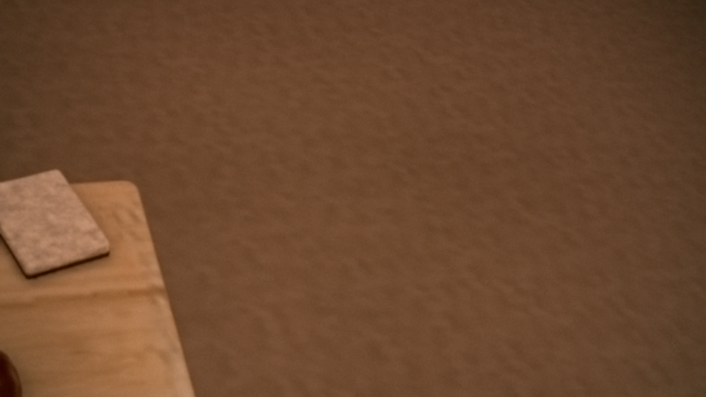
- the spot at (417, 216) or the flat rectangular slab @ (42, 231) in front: the flat rectangular slab @ (42, 231)
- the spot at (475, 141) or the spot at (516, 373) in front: the spot at (516, 373)
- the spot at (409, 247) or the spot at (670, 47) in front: the spot at (409, 247)
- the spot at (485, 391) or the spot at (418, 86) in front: the spot at (485, 391)
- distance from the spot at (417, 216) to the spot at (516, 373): 0.33 m
